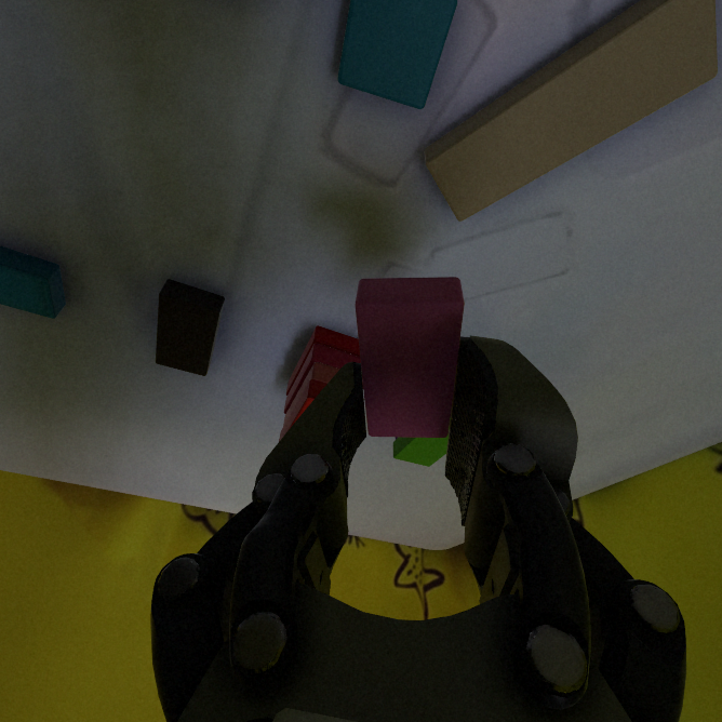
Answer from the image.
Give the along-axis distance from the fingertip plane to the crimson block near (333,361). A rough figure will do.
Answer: 6 cm
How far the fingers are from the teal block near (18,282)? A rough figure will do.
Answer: 20 cm
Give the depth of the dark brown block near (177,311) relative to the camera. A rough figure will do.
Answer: 21 cm
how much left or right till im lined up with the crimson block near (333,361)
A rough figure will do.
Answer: 4 cm left
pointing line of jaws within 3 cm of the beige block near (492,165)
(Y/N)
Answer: N
